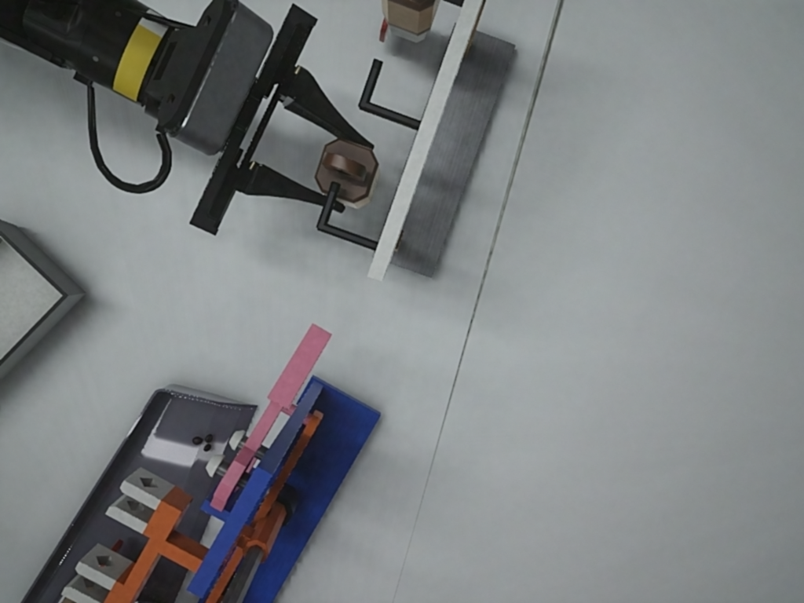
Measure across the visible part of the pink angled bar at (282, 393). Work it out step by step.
Actual size ≈ 12.1 cm
Opposite edges: (214, 507), (322, 328)
Apparent size = √((322 − 214)² + (507 − 328)²) = 209 px
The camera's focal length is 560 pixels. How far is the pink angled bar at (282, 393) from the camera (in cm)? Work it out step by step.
Depth = focal length × actual size / apparent size = 560 × 12.1 / 209 = 32.4 cm
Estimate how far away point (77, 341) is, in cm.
53.0
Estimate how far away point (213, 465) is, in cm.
31.7
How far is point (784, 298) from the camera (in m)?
0.534
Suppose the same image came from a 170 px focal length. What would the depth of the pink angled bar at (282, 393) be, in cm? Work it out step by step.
Depth = focal length × actual size / apparent size = 170 × 12.1 / 209 = 9.8 cm
